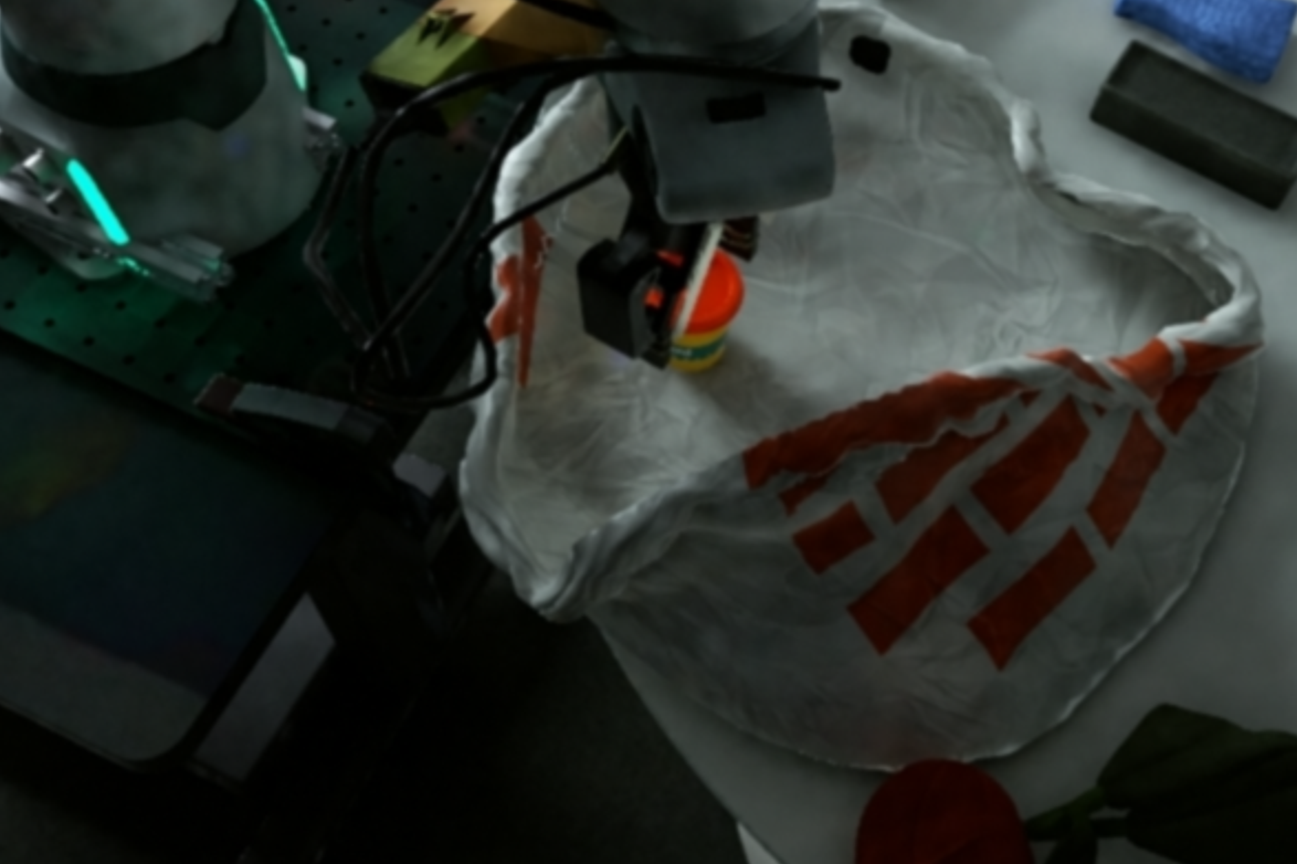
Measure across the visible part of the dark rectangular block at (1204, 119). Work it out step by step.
Physical size: about 5.7 cm
Edges: (1182, 166), (1224, 81)
Size in pixels = sqrt((1224 - 1182)^2 + (166 - 81)^2) = 95 px
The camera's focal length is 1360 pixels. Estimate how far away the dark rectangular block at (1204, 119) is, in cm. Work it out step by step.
Depth = focal length * physical size / size in pixels = 1360 * 5.7 / 95 = 81.6 cm
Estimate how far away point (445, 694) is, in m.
1.676
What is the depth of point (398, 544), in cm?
75.5
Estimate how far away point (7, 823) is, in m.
1.551
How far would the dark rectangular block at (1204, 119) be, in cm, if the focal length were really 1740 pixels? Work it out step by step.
Depth = focal length * physical size / size in pixels = 1740 * 5.7 / 95 = 104.4 cm
